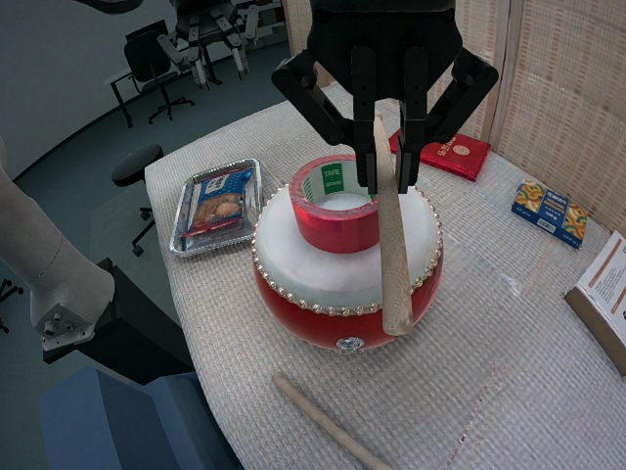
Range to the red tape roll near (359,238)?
270 mm

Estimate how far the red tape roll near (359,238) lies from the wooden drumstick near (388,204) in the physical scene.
88 mm

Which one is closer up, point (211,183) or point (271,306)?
point (271,306)

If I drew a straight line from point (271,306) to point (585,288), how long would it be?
439 mm

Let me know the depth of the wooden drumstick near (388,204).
185 mm

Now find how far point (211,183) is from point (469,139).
590 mm

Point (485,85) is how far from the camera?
128 mm

